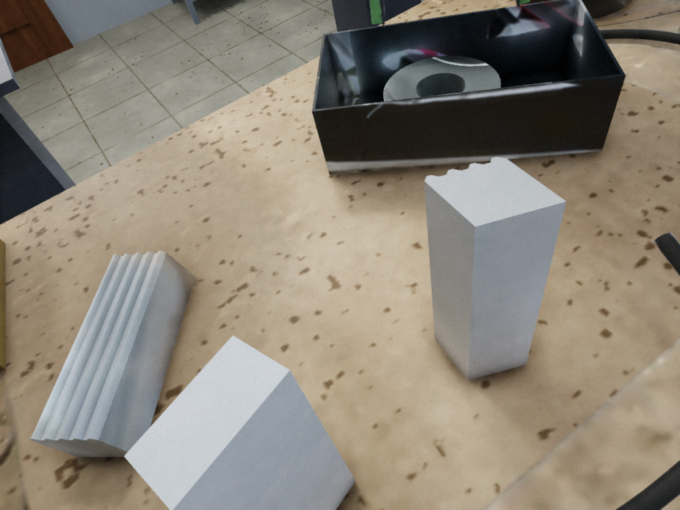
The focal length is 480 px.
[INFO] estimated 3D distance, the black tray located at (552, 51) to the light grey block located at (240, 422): 35.5 centimetres
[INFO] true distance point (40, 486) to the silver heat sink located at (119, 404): 5.9 centimetres
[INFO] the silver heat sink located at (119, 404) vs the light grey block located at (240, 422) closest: the light grey block
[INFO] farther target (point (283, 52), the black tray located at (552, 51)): point (283, 52)
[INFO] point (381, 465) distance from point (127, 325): 15.0 centimetres
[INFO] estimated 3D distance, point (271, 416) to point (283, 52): 221.7 centimetres
